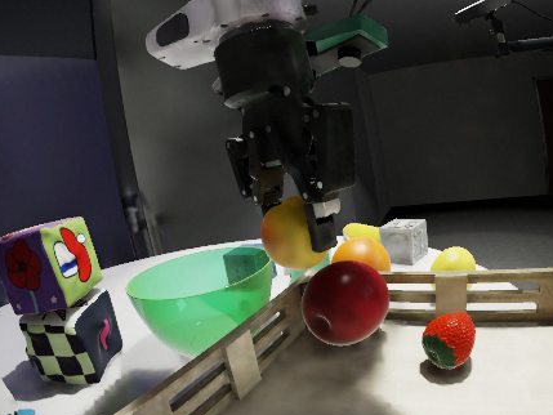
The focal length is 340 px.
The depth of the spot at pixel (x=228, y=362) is 22.6 cm.
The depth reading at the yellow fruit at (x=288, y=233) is 25.1 cm.
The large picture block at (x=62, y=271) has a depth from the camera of 26.0 cm.
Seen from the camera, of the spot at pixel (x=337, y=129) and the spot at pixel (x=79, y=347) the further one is the spot at pixel (x=79, y=347).
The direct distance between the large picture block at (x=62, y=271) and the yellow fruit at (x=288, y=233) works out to 20.4 cm.
